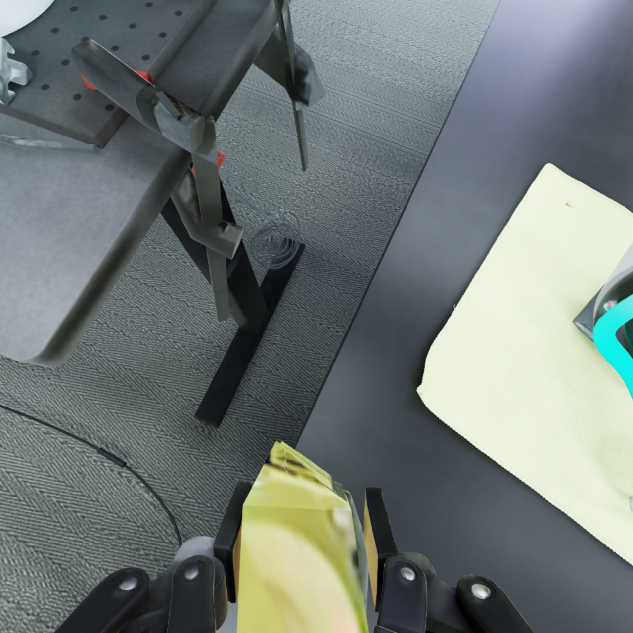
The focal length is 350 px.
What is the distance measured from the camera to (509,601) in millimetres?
97

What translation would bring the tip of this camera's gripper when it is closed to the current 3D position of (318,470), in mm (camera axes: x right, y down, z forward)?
(5, -11, 1)

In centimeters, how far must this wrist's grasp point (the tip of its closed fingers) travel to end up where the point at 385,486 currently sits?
16.8

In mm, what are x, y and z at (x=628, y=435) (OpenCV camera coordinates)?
(279, 106, 309)

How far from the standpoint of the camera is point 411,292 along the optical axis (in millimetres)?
350

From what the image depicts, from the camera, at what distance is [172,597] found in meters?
0.092

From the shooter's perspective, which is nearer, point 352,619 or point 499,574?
point 352,619

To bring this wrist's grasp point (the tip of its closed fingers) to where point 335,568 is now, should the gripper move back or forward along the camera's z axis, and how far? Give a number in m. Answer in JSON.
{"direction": "back", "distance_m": 0.034}

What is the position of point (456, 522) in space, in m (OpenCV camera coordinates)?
(0.116, 0.171, 0.287)

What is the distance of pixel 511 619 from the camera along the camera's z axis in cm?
9.1

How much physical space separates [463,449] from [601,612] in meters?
0.151

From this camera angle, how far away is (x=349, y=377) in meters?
0.322

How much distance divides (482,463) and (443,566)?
0.088m

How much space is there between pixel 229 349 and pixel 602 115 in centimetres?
90.1

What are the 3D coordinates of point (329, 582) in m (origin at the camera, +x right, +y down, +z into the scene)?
(0.004, 0.091, 0.117)

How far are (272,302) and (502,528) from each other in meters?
0.840

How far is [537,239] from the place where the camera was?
369 millimetres

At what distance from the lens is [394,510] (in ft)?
0.949

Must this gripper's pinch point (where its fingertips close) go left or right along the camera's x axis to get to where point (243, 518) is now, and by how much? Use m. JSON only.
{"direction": "left", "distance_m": 0.022}

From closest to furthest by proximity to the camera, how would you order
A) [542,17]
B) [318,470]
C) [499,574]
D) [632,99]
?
[318,470] < [499,574] < [632,99] < [542,17]

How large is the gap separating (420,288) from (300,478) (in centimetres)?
25.9

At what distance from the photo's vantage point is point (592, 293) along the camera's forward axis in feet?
1.152

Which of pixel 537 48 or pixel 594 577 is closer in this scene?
pixel 594 577

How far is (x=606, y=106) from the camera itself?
0.432 meters

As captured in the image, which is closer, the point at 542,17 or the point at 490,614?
the point at 490,614

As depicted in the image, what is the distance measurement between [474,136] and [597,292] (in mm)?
222

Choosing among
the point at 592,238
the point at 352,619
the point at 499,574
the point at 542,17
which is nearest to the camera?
the point at 352,619
